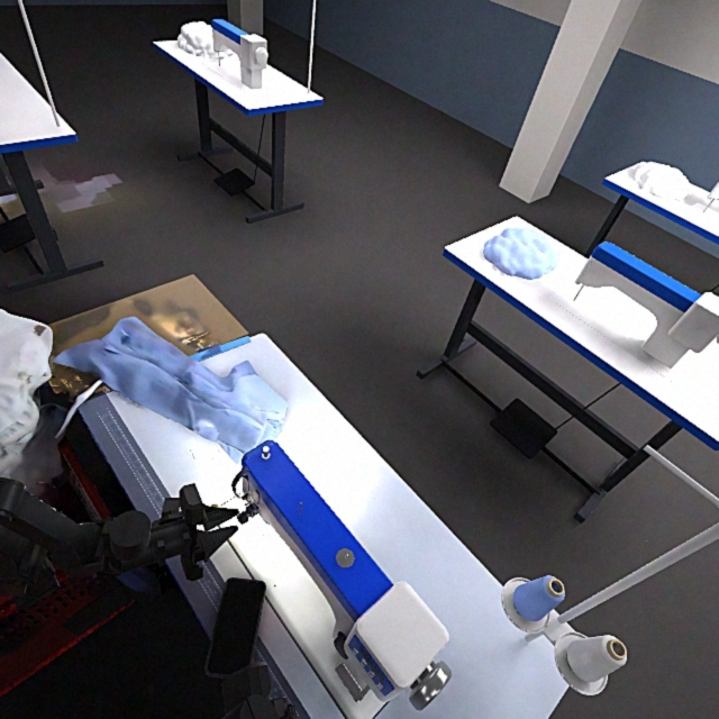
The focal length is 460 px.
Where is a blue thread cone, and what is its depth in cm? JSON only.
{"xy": [527, 598], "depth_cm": 78.2}
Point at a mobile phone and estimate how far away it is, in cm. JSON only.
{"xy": [234, 615], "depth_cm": 86.9}
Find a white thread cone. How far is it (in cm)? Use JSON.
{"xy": [611, 656], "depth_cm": 69.7}
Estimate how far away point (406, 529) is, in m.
1.043
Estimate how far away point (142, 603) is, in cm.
110.2
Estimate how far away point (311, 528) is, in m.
0.777
